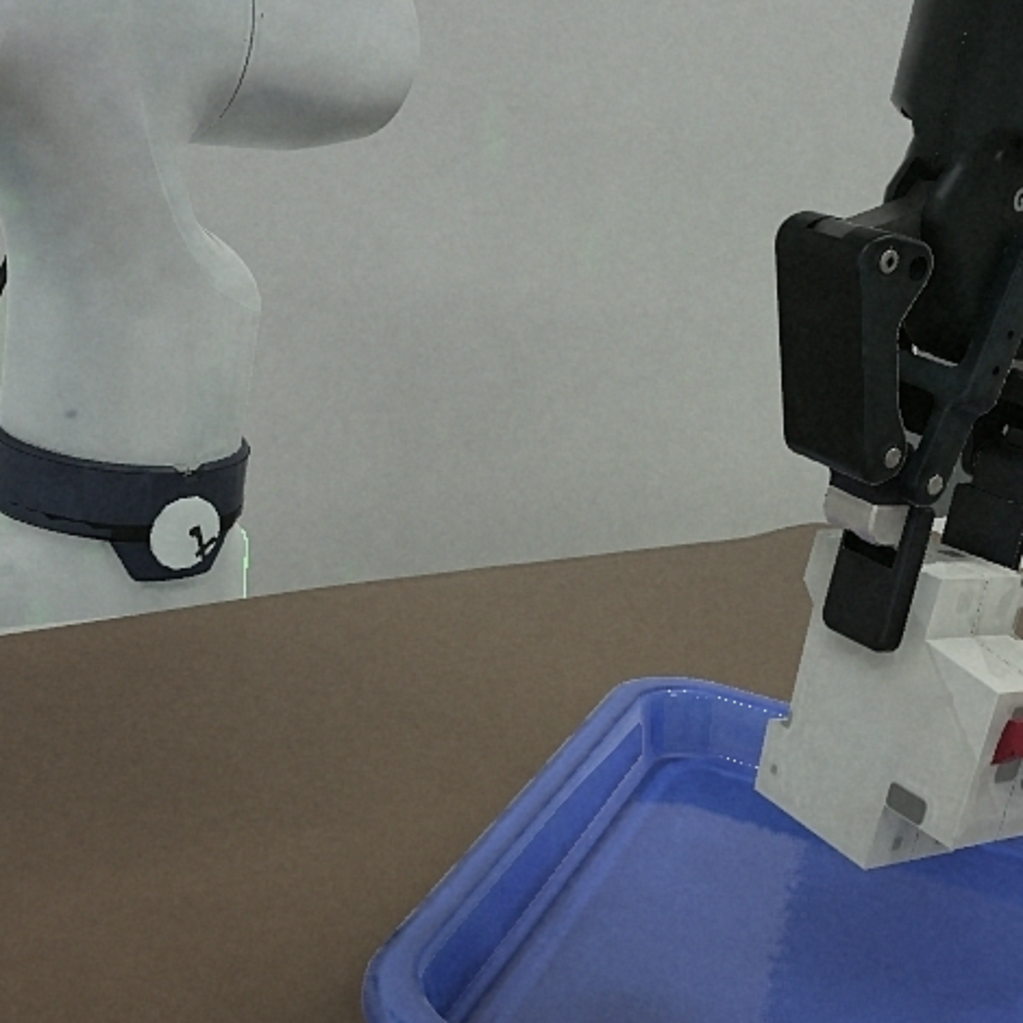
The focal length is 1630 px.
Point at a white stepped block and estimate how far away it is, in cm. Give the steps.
Position in the image: (974, 745)
Edges: (905, 861), (981, 557)
Size in the image = √((981 - 905)² + (861 - 557)²) = 313 px
True size ≈ 7.9 cm
Depth = focal length · true size / size in the image = 1630 · 7.9 / 313 = 41.1 cm
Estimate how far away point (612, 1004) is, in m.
0.44
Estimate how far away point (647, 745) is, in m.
0.59
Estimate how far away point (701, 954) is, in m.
0.47
